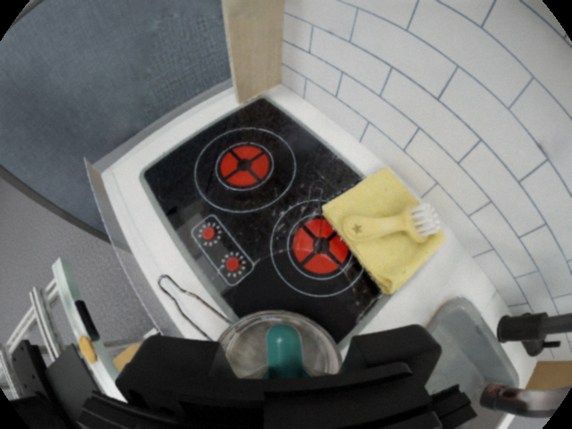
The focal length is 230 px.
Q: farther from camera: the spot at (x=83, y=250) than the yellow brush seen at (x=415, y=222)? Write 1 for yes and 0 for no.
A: 1
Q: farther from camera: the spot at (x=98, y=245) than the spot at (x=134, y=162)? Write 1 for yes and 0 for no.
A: 1
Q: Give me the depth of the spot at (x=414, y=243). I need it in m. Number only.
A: 0.204
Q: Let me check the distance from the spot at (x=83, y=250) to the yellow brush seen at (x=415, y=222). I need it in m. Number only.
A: 1.264
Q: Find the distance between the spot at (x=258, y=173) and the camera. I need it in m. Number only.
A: 0.231
